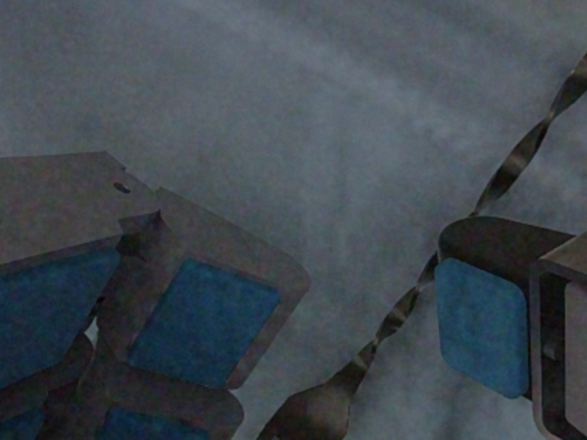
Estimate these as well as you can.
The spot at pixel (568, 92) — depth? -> Estimated at 16.0 cm.
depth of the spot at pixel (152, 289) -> I'd say 14.3 cm.
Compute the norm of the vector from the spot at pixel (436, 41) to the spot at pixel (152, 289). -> ~7.5 cm
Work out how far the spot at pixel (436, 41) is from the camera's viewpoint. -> Its depth is about 16.8 cm.
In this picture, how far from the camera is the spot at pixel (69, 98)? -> It's 20.4 cm away.
